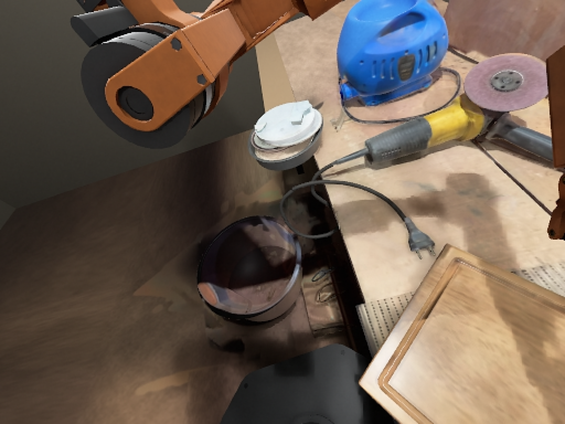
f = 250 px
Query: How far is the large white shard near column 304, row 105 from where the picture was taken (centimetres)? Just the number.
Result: 57.8
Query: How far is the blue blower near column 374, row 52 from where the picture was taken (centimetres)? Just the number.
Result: 52.3
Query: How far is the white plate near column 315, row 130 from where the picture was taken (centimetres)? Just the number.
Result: 54.7
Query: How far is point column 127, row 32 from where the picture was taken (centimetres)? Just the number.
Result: 14.2
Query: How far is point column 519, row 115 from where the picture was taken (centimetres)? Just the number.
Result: 47.1
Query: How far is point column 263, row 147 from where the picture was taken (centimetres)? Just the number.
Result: 57.7
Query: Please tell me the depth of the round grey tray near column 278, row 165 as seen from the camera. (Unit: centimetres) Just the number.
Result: 54.9
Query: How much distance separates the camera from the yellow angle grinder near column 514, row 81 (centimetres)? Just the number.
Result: 38.9
